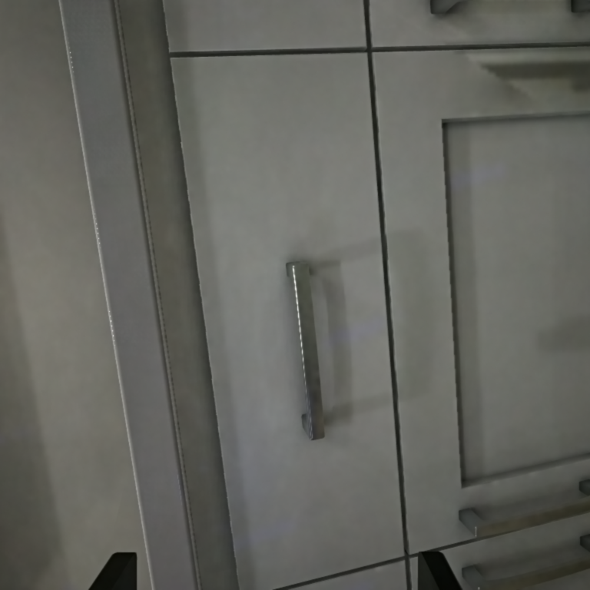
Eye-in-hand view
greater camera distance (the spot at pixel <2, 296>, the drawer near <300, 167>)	the spot at pixel <2, 296>
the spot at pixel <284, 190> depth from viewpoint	399 mm
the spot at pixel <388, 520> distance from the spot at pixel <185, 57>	455 mm
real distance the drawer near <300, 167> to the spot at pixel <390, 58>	123 mm
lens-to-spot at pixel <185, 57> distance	380 mm
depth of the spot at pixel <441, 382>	453 mm
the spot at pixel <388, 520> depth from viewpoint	458 mm
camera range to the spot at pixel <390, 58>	405 mm
